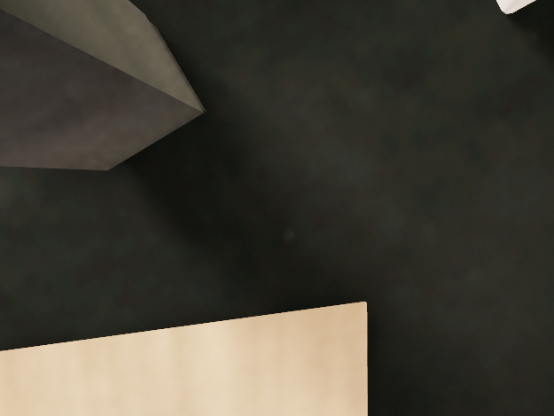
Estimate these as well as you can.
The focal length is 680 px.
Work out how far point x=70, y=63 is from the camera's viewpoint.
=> 14 centimetres
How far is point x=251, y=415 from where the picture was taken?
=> 27 centimetres
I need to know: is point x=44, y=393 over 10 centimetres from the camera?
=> Yep
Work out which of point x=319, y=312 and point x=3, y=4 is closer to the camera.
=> Point x=3, y=4
